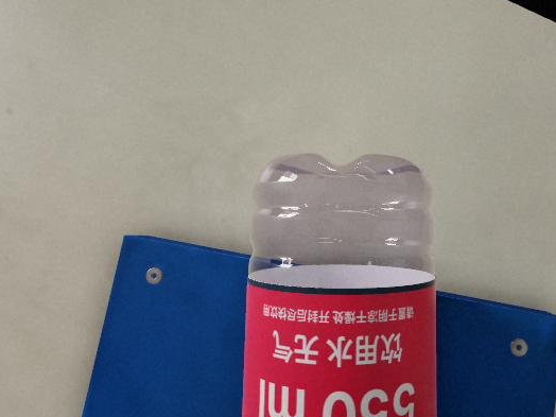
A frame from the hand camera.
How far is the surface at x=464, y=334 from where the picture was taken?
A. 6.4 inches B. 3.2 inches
A.
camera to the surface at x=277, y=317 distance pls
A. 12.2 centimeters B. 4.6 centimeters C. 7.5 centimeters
A.
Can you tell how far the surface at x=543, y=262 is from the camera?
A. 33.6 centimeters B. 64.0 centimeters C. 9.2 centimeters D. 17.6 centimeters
D.
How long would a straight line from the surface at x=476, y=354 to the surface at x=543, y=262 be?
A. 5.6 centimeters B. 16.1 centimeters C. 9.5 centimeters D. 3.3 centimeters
A.
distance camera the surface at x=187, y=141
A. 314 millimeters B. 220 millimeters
B.
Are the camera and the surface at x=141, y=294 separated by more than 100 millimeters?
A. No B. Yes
B.
